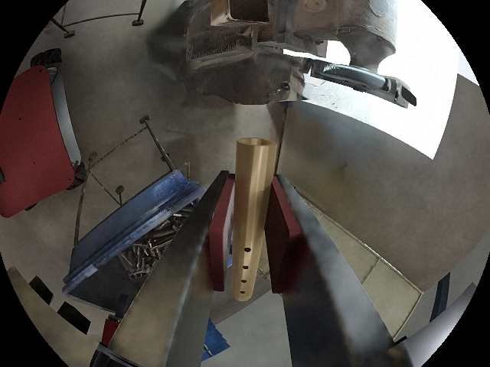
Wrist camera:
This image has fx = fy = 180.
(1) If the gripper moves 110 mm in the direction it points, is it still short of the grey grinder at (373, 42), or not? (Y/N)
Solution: Y.
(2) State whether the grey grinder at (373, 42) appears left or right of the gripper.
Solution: Right.
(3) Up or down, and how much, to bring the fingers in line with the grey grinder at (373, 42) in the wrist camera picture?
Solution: 245 mm up.
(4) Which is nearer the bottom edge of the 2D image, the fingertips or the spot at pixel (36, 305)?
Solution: The spot at pixel (36, 305).
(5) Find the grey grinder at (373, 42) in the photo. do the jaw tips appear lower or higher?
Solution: Lower.
